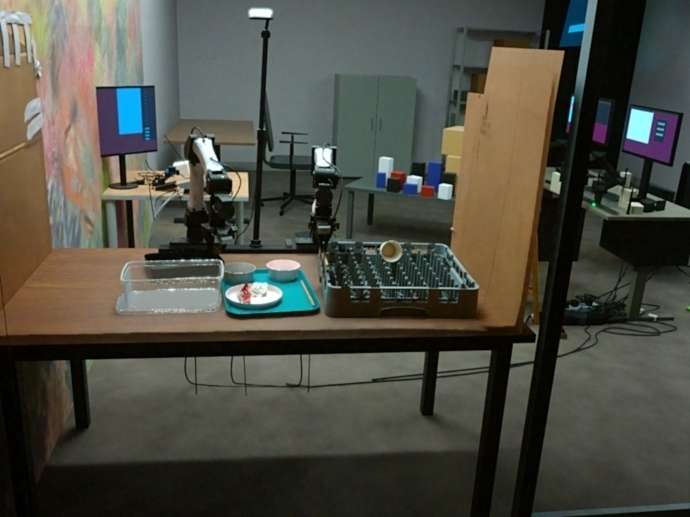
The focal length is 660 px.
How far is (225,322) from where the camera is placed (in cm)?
203.7

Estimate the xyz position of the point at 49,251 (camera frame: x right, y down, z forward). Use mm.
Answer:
(-1143, -28, 2568)

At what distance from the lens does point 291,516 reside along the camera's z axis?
232.4 cm

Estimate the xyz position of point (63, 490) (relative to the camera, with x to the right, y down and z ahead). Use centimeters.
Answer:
(-101.5, 83.8, 239.8)

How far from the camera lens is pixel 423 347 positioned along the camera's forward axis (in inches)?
81.55

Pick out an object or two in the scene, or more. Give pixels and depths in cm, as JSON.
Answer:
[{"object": "grey dishwasher rack", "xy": [443, 294], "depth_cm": 226.9}, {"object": "grey bowl", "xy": [230, 277], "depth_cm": 232.0}, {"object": "clear plastic bin", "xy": [189, 286], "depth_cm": 209.0}, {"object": "pink bowl", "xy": [290, 273], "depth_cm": 237.3}]

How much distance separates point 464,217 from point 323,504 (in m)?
1.21

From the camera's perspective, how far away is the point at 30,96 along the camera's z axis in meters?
2.35

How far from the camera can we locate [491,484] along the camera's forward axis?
2.26 metres

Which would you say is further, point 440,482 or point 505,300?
point 440,482

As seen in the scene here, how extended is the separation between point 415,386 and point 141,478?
4.443ft

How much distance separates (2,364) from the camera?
1.88 m

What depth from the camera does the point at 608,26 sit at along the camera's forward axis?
1.78 meters

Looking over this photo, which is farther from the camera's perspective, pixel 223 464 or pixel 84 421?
pixel 84 421

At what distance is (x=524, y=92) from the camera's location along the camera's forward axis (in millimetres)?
2067

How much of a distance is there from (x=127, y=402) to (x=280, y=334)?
4.405ft

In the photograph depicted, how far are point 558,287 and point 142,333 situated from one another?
124.4cm

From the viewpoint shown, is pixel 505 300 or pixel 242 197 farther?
pixel 242 197
